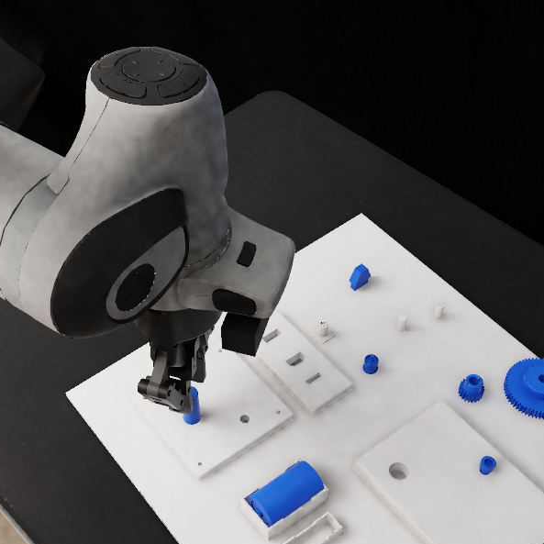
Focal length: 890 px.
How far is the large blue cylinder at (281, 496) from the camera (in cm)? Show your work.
Real size ≈ 6.3 cm
Opposite edges: (256, 514), (317, 472)
Size in the image = √((317 − 256)² + (514 − 472)²) = 74 px
Depth = focal length × real size ÷ size in the image = 890 × 6.3 ÷ 74 = 75.8 cm
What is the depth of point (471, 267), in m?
0.929
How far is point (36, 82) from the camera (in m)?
1.831
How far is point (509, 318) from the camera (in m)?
0.887
